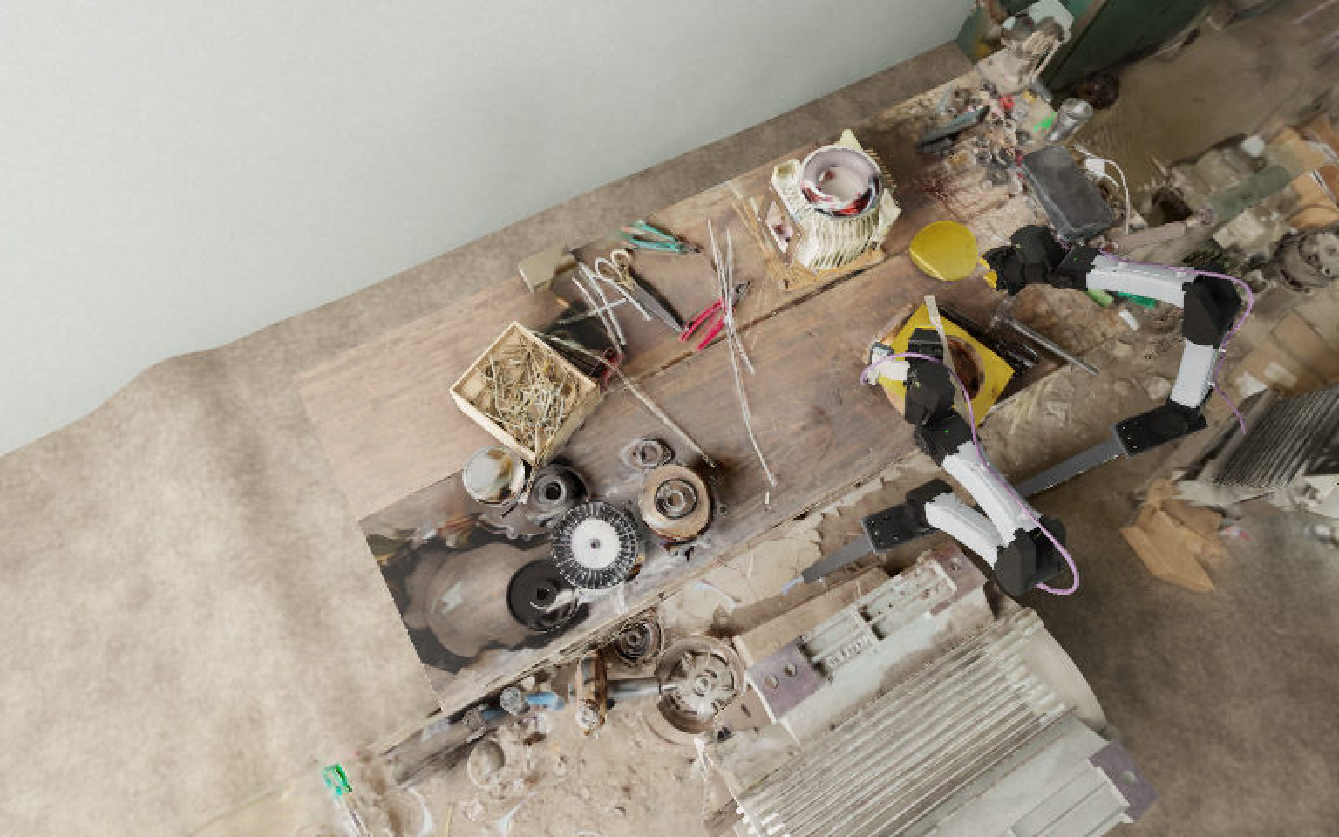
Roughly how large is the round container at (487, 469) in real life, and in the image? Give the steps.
Actual size: about 12.0 cm
Edges: (462, 476), (524, 476)
Size in pixels = 524 - 462 = 62 px
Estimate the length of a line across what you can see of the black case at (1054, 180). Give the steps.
Actual size: about 25.2 cm
Edges: (1031, 151), (1095, 231)
Size in pixels = sqrt((1095 - 1031)^2 + (231 - 151)^2) = 102 px
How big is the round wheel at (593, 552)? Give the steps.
Actual size: about 16.0 cm
Edges: (567, 578), (628, 518)
Size in pixels = sqrt((628 - 567)^2 + (578 - 518)^2) = 86 px
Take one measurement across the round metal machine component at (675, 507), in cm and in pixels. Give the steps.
Actual size: about 17.6 cm
Edges: (634, 521), (716, 495)
Size in pixels = sqrt((716 - 634)^2 + (521 - 495)^2) = 86 px
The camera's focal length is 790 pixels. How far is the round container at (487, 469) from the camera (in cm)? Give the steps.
Distance from the camera = focal length * actual size / size in pixels = 790 * 12.0 / 62 = 152.9 cm
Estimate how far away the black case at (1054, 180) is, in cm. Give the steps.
Distance from the camera = focal length * actual size / size in pixels = 790 * 25.2 / 102 = 195.2 cm
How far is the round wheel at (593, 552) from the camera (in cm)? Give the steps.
Distance from the camera = focal length * actual size / size in pixels = 790 * 16.0 / 86 = 147.0 cm
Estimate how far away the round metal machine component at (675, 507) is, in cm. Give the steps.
Distance from the camera = focal length * actual size / size in pixels = 790 * 17.6 / 86 = 161.7 cm
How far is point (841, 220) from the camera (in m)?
1.641
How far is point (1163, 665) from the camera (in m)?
2.570
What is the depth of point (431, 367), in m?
1.696
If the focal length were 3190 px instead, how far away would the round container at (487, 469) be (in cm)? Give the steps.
Distance from the camera = focal length * actual size / size in pixels = 3190 * 12.0 / 62 = 617.4 cm
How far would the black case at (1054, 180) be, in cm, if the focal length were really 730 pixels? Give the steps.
Distance from the camera = focal length * actual size / size in pixels = 730 * 25.2 / 102 = 180.4 cm
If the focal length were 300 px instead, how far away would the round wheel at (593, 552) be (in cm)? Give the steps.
Distance from the camera = focal length * actual size / size in pixels = 300 * 16.0 / 86 = 55.8 cm
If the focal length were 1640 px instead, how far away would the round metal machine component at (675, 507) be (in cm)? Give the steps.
Distance from the camera = focal length * actual size / size in pixels = 1640 * 17.6 / 86 = 335.6 cm
